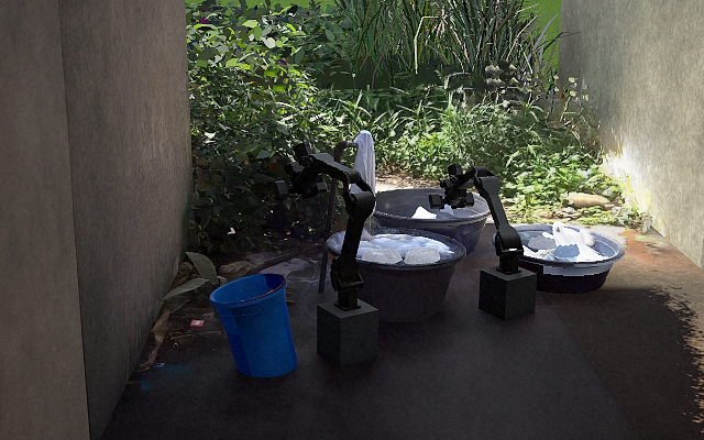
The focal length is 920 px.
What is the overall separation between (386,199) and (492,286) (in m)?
0.988

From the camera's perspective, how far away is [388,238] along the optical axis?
340.5 centimetres

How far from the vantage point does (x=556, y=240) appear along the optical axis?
3.641m

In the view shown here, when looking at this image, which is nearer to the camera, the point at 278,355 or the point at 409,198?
the point at 278,355

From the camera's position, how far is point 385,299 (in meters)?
3.128

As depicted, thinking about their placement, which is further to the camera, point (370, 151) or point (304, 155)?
point (370, 151)

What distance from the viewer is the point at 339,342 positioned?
2811 mm

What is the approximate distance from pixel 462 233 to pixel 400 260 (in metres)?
0.638

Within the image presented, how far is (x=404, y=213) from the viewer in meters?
4.114

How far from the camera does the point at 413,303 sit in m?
3.139

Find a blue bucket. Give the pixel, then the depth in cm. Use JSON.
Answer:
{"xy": [256, 325], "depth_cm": 272.3}

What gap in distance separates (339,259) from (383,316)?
1.361 ft

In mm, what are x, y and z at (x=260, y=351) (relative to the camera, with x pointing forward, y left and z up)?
(2749, 275, -393)

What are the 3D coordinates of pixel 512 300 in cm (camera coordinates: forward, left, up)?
(317.0, -55.3, -27.9)

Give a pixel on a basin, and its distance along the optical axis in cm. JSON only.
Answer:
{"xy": [564, 273], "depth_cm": 334.7}

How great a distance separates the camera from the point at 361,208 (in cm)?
270.5

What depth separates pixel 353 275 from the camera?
2.852 metres

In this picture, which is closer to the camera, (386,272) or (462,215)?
(386,272)

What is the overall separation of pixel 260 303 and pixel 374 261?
0.537 meters
